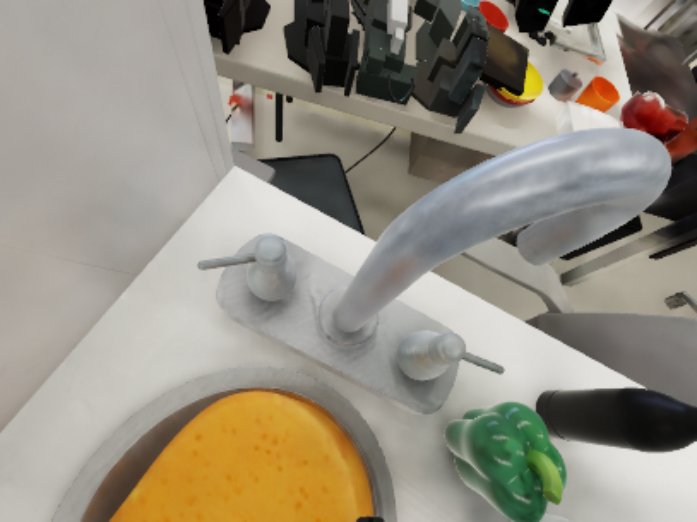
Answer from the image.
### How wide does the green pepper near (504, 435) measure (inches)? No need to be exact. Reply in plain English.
I'd say 2 in.

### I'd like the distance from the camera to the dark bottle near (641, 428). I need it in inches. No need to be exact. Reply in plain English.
6 in from the camera.

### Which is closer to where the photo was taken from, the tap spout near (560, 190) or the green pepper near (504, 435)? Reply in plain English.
The tap spout, it seems.

